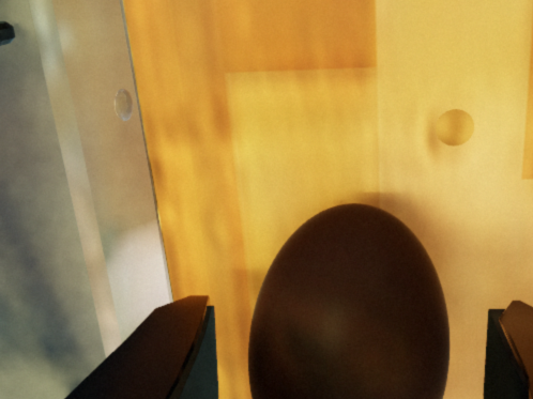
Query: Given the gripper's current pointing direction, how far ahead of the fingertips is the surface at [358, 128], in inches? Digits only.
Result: 0.7
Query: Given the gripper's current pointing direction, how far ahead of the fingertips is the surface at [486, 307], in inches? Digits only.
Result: 0.7
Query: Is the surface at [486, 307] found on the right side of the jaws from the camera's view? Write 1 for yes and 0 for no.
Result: 1
